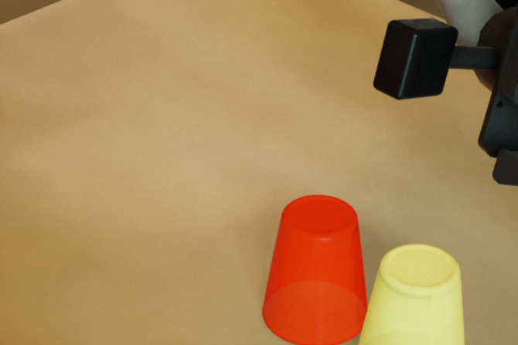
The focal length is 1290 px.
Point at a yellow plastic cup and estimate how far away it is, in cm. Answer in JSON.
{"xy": [428, 289], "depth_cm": 82.0}
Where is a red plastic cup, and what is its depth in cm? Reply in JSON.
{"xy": [325, 303], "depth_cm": 88.6}
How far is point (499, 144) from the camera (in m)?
0.78
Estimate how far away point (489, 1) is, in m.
0.81
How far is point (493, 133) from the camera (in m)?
0.77
